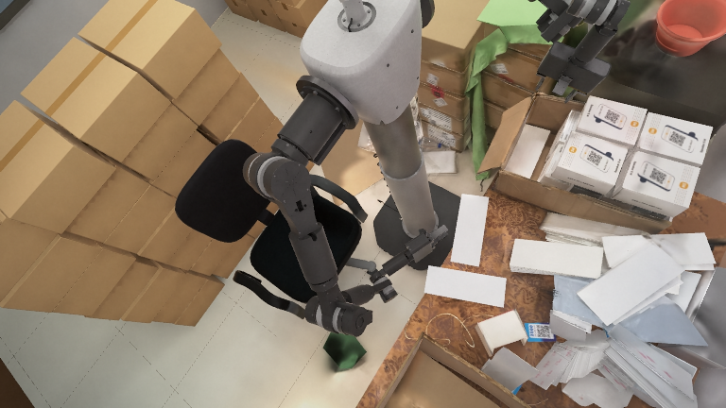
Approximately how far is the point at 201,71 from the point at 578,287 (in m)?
1.613

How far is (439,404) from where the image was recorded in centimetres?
114.3

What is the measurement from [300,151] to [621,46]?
5.125 feet

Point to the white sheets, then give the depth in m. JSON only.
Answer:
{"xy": [695, 254], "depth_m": 1.030}

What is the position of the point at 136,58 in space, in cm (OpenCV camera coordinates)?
(-84.2, -54.3, 139.3)

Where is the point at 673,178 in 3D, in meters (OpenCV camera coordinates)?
(0.826, -0.069, 0.997)

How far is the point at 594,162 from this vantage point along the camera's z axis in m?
1.063

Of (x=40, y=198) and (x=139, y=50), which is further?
(x=139, y=50)

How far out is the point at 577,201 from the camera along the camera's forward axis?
1.135 metres

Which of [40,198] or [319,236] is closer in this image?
[319,236]

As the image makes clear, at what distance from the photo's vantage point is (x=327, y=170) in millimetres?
2531

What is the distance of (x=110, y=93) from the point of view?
1.356 metres

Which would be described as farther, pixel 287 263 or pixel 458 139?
pixel 458 139

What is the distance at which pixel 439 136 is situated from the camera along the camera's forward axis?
234.0 cm

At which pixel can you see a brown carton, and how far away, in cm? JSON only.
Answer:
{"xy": [535, 195], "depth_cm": 122.3}

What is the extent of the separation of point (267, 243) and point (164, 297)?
675 mm

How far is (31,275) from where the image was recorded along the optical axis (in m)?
1.384

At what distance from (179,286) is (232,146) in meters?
1.003

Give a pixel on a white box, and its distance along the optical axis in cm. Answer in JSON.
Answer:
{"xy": [662, 177], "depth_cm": 100.4}

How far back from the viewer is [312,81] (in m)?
0.839
